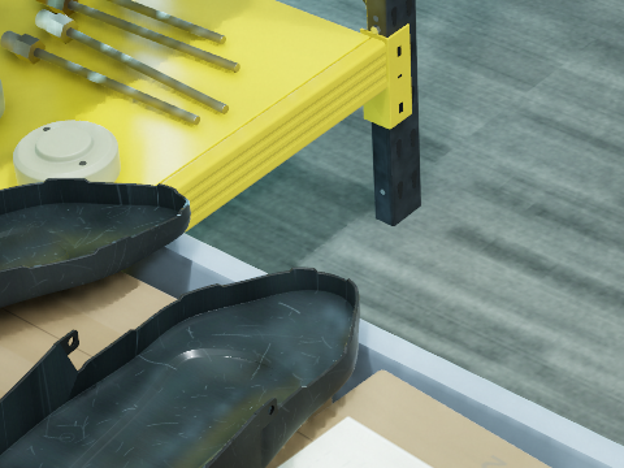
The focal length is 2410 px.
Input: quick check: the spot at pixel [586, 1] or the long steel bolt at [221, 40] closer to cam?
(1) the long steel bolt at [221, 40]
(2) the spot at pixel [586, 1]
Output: (1)
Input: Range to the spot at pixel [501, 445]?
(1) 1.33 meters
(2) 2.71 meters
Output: (1)
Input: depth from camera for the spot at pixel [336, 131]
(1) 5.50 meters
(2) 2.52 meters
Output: (2)
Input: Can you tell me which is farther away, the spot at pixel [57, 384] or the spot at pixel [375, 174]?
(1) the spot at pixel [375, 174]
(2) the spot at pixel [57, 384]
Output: (1)
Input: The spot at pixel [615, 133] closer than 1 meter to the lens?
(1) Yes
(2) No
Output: (2)
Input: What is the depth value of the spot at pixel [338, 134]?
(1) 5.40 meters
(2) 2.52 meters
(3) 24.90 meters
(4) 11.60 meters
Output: (2)
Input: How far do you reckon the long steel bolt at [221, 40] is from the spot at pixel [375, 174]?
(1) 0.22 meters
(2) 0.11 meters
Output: (1)
